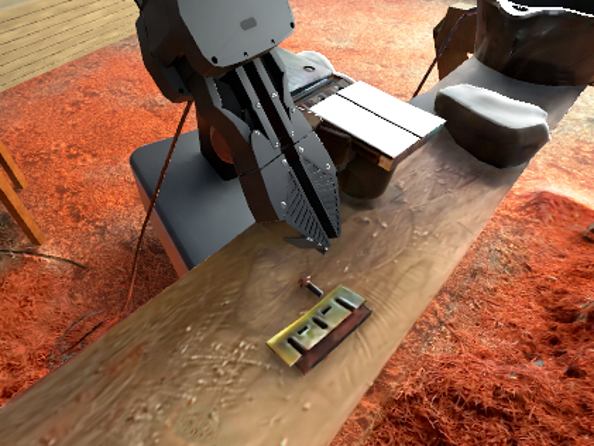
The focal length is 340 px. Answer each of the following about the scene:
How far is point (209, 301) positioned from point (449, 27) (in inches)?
41.81

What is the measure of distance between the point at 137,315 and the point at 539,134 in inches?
16.88

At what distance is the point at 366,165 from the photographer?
32.9 cm

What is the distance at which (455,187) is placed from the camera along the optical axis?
1.300 feet

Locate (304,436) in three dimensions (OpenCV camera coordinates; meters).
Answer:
(0.003, 0.132, 0.208)

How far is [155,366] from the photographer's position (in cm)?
22.3

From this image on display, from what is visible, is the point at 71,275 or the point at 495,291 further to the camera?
the point at 495,291

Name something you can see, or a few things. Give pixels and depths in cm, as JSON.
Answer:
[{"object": "slotted metal plate", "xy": [325, 333], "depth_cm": 25.1}, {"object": "grey stone block", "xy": [521, 130], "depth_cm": 39.5}, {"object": "large round basin", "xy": [577, 23], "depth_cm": 51.3}]

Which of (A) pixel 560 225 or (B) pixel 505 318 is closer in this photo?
(B) pixel 505 318

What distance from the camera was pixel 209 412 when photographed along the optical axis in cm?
20.8

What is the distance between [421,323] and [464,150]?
0.79 meters

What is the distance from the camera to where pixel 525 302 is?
122.0cm

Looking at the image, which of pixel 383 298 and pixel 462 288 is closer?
pixel 383 298

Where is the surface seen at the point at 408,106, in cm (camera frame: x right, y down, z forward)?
(9.6, -10.5, 34.3)

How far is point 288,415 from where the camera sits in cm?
21.5

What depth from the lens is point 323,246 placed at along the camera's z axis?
0.816 feet

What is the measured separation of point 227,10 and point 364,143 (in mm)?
152

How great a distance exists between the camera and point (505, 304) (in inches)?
47.47
